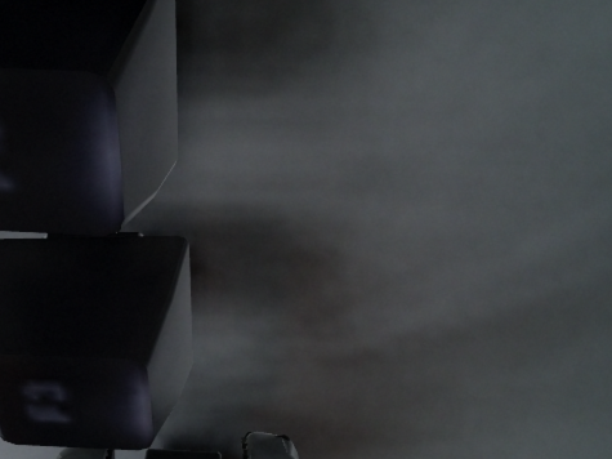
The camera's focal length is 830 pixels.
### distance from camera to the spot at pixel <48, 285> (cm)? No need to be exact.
6

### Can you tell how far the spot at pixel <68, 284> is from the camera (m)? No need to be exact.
0.06

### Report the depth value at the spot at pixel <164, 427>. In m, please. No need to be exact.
0.10

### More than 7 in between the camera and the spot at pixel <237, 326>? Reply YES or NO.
NO

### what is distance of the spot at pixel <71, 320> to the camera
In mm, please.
62

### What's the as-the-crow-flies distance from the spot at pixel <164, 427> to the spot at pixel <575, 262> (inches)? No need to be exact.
2

